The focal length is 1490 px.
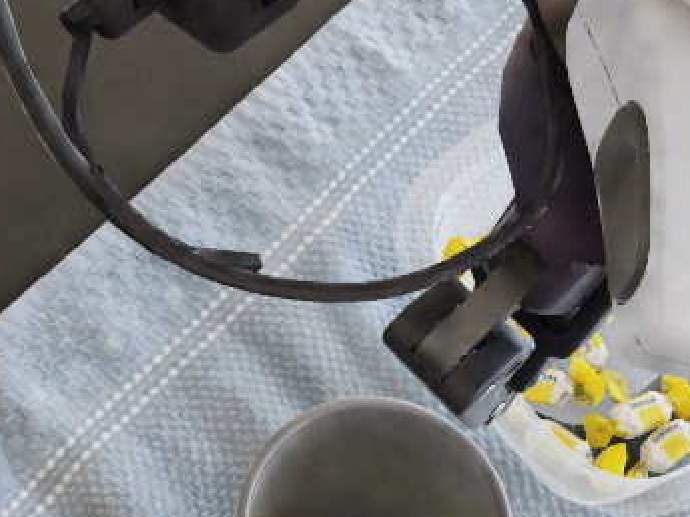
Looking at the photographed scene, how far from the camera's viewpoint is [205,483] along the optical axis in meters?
0.566

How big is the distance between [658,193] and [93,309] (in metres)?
0.383

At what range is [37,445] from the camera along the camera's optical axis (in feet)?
1.836

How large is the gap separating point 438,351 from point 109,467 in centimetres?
24.9

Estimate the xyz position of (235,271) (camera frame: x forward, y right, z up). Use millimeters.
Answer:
(265, -19, -2)

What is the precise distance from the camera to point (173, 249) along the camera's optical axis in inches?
10.44

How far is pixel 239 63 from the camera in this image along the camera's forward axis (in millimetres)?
664

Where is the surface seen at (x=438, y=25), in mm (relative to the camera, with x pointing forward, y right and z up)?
(688, 42, 106)

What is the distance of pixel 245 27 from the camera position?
287 mm

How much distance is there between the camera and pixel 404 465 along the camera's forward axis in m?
0.510

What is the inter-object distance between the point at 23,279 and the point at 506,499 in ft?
0.758

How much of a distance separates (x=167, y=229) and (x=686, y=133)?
0.392 metres

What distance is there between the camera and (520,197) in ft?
1.080

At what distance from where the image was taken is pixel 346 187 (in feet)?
2.091

